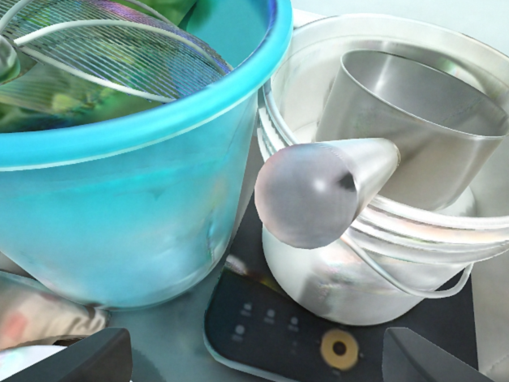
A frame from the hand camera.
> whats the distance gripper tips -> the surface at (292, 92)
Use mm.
Close to 327 millimeters.
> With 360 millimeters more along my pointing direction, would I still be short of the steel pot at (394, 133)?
no
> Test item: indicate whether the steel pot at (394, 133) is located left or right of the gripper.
I'd say right.
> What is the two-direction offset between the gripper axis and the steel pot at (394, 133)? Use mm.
Move 89 millimeters right and 31 millimeters up.
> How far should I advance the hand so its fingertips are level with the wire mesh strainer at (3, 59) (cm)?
15.4 centimeters from the fingertips.
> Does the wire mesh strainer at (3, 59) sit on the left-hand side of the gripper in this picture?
yes
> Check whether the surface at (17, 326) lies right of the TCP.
no
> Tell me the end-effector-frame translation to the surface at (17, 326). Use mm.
Move the gripper 259 millimeters left, 162 millimeters down and 272 millimeters forward.
